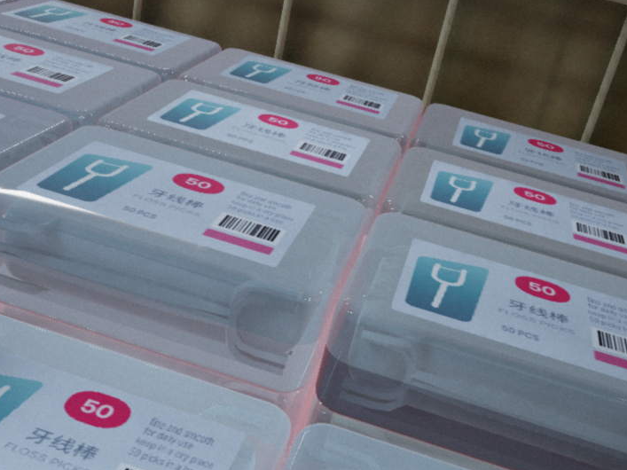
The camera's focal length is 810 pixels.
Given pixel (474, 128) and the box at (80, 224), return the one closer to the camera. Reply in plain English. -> The box at (80, 224), it seems.
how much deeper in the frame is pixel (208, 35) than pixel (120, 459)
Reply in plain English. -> Depth difference is 19.3 cm.
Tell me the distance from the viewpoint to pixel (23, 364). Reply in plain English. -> It's about 16.5 cm away.
